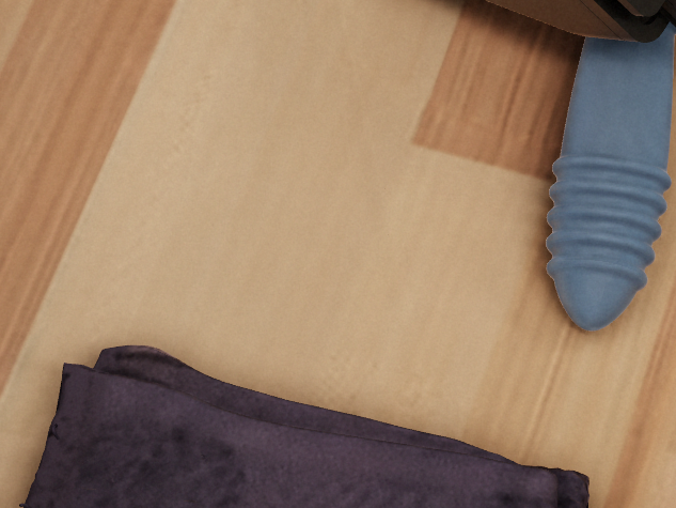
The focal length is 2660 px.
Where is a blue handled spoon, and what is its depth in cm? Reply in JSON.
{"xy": [625, 196], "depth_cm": 53.3}
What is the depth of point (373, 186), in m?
0.555
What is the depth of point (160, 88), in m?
0.569
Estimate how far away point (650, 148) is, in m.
0.537
